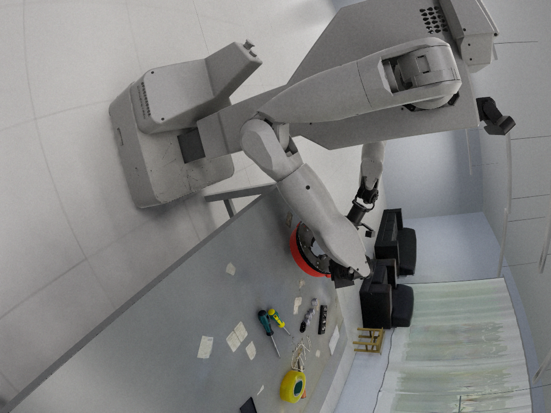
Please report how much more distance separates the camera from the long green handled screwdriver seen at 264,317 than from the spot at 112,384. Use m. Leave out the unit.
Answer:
0.399
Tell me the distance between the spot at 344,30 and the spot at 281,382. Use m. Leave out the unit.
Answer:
1.177
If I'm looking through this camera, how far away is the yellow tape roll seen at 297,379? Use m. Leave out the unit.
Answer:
0.854
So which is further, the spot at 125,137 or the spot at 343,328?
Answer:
spot at 343,328
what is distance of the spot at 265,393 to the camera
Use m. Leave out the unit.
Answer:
0.749
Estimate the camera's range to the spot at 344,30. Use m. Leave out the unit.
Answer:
0.555
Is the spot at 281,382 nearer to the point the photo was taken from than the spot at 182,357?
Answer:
No
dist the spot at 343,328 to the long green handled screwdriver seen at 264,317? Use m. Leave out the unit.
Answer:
0.967
